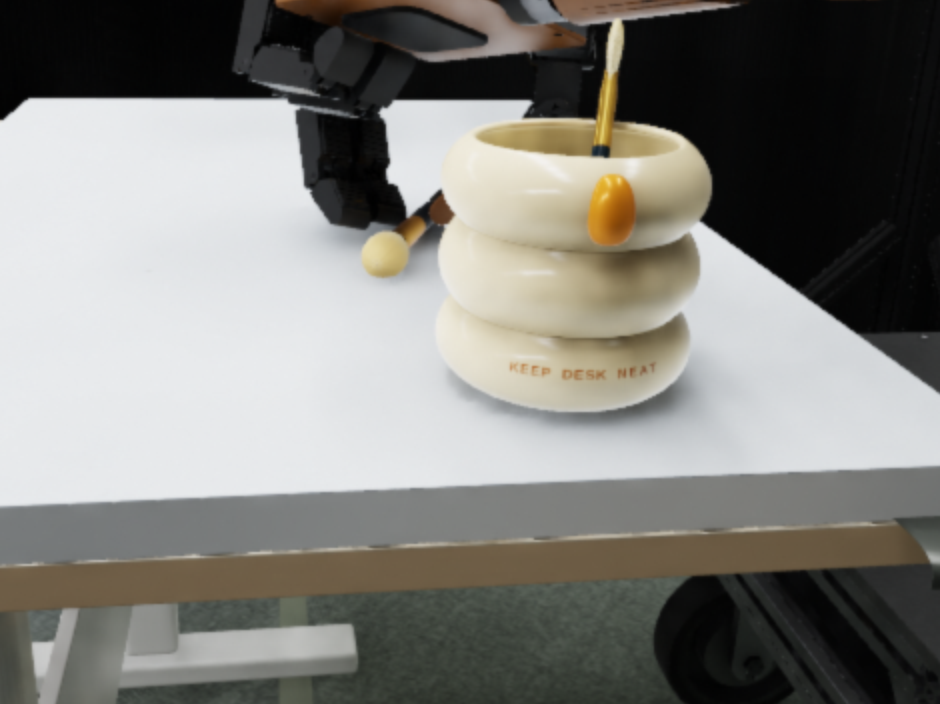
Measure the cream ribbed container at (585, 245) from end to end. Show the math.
Real span: about 10.1 cm
Edges: (438, 261), (699, 268)
Span in pixels = sqrt((699 - 438)^2 + (268 - 261)^2) = 261 px
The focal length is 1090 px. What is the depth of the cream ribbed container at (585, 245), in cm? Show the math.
Distance = focal length * real span / span in pixels = 1090 * 10.1 / 261 = 42.2 cm
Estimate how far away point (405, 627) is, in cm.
133.3
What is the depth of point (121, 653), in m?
0.943
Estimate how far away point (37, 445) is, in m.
0.390
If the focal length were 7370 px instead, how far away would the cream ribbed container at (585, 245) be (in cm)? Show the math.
Distance = focal length * real span / span in pixels = 7370 * 10.1 / 261 = 285.2 cm
